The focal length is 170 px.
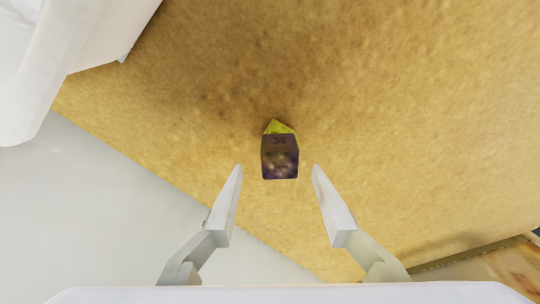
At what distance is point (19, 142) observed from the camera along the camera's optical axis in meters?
0.115

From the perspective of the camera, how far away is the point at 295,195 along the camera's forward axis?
0.941 ft

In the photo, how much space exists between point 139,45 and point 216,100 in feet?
0.289

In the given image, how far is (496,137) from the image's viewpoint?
23.0 centimetres

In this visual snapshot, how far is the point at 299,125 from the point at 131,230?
240 mm

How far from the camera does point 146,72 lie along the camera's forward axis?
0.183m

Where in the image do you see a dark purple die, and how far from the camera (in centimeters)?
[275,164], 16.0 centimeters

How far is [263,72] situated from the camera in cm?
18.4

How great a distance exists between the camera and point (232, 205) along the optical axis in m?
0.116

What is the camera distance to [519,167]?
25.9cm

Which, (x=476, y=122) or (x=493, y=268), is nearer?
(x=476, y=122)

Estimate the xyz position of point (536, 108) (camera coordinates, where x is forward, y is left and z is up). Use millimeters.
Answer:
(209, -333, 54)

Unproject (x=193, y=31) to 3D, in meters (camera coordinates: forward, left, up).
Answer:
(0.164, 0.075, 0.118)

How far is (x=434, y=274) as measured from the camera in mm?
408

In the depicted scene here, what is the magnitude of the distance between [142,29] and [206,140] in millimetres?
128

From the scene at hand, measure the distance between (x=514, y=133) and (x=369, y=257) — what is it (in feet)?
1.051

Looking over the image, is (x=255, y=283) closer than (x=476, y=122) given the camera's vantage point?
No

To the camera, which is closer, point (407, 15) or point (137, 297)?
point (137, 297)
